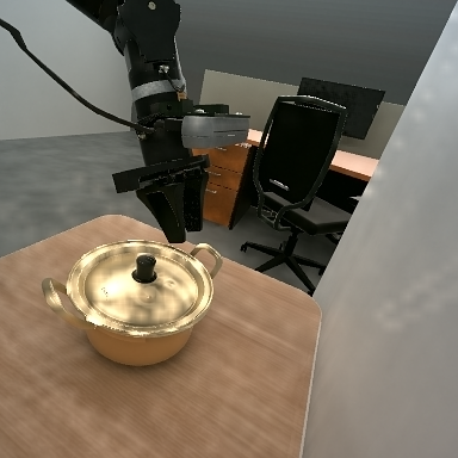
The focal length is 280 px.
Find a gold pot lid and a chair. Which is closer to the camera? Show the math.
Gold pot lid: at (173, 280), depth ≈ 32.4 cm
Chair: at (309, 159), depth ≈ 133.6 cm
Depths: 32.4 < 133.6
Closer to the camera: gold pot lid
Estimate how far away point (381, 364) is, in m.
0.177
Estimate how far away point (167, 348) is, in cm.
29.6
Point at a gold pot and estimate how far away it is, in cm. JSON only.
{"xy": [123, 348], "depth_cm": 28.1}
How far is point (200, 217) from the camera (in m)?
0.347
